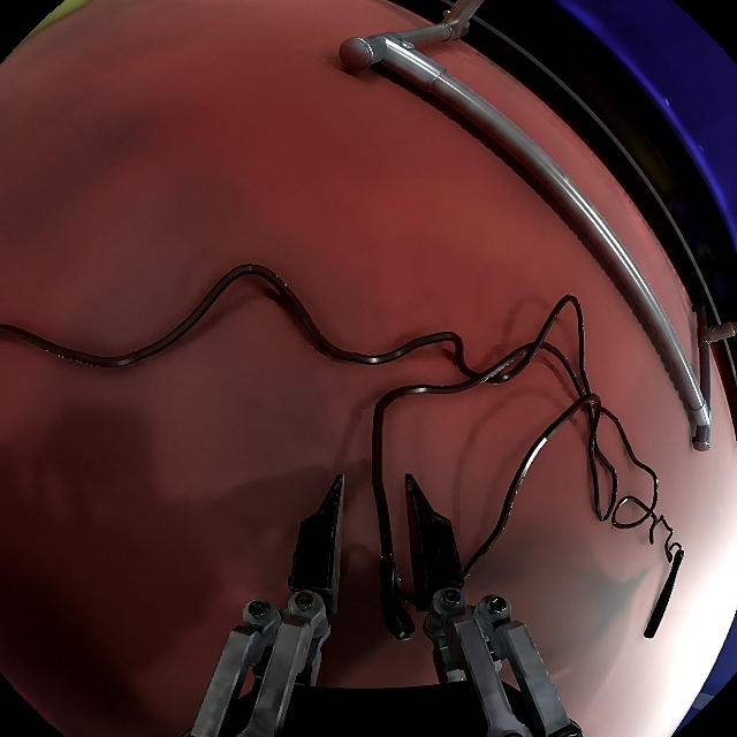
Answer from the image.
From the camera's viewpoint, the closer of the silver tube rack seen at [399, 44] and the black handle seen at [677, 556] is the silver tube rack.
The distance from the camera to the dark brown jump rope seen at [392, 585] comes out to 10 centimetres.
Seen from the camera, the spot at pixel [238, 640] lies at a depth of 6 centimetres.
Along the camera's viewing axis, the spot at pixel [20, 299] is 10 centimetres out.
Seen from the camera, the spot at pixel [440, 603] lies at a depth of 7 centimetres.
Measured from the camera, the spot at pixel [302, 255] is 16 centimetres away.
